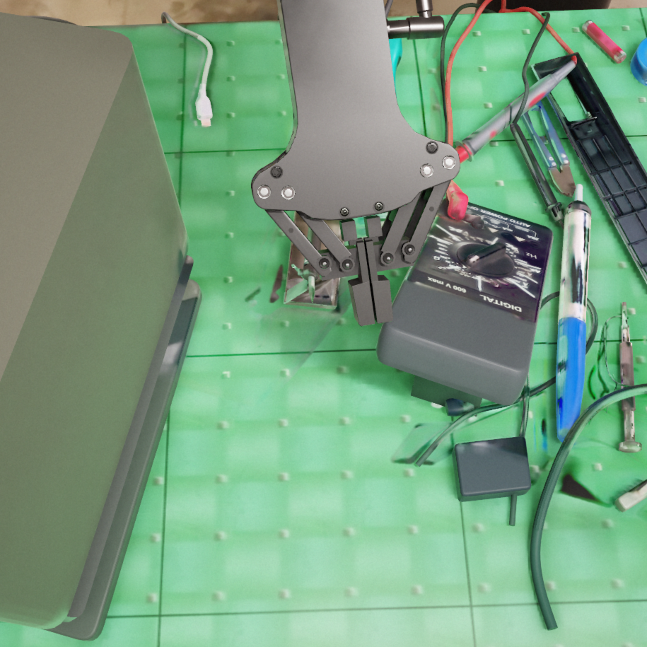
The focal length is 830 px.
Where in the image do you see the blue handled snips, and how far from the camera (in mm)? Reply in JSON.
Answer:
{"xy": [565, 182], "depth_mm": 616}

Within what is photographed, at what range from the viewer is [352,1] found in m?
0.338

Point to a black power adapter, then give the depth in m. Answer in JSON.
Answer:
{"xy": [501, 462], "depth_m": 0.524}

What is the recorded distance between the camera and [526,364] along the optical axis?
0.439m

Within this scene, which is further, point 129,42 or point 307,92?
point 129,42

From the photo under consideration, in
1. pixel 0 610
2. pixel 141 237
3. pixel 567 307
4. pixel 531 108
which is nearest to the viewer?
pixel 0 610

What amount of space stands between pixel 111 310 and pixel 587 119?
0.403m

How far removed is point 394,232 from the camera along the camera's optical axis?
0.365 m

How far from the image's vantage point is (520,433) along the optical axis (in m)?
0.540

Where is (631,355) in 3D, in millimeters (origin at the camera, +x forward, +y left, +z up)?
(558, -205, -21)

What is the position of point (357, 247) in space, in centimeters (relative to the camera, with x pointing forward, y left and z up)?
(36.6, -1.5, 3.4)

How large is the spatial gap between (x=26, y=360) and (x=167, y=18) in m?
0.445

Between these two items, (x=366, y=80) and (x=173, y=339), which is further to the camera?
(x=173, y=339)

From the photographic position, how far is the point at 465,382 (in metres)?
0.444

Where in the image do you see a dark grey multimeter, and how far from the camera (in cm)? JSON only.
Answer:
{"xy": [455, 333], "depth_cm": 45.0}

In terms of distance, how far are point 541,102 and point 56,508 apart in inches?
18.21

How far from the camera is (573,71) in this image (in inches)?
25.91

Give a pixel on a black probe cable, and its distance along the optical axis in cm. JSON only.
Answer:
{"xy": [449, 23], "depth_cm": 67.0}

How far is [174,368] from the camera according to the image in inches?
21.96

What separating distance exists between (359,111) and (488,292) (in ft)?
0.590

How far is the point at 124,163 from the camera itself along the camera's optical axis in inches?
15.51
